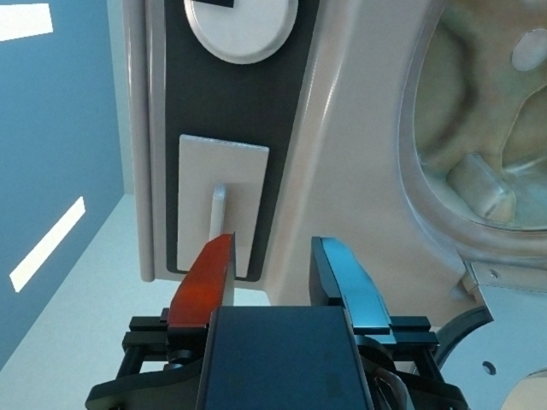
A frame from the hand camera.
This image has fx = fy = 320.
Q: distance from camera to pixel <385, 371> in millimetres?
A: Close to 63 millimeters.
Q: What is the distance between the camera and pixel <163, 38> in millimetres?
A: About 154 millimeters.
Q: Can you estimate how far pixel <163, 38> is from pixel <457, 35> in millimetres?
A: Estimated: 228 millimeters.
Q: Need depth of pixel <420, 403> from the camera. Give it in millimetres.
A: Pixel <420, 403> sits about 86 millimeters away.
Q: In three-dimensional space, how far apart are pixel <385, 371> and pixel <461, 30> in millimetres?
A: Around 272 millimeters.
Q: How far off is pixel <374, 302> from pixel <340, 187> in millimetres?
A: Best guess: 89 millimeters.
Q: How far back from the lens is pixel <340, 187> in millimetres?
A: The depth is 181 millimeters.
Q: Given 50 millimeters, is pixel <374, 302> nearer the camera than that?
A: no
